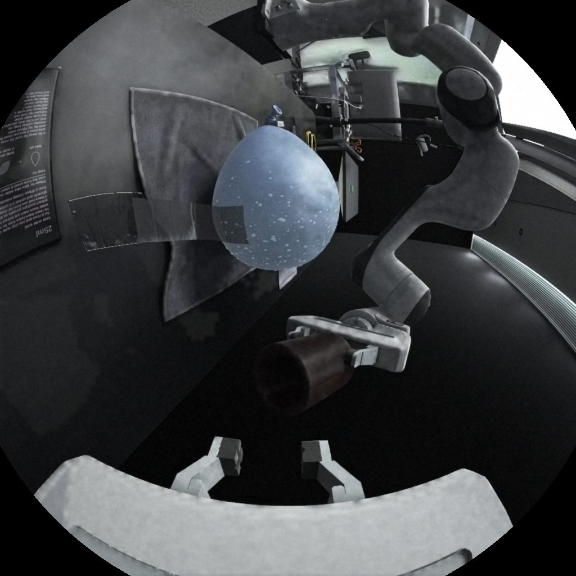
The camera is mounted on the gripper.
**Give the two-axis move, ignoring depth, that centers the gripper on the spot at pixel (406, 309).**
Right: 0.218 m; up: 0.012 m.

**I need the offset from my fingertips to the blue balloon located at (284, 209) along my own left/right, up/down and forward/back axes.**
Right: 0.006 m; up: 0.152 m; forward: 0.149 m.

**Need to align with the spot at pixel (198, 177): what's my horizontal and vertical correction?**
Left: 0.116 m; up: 0.215 m.

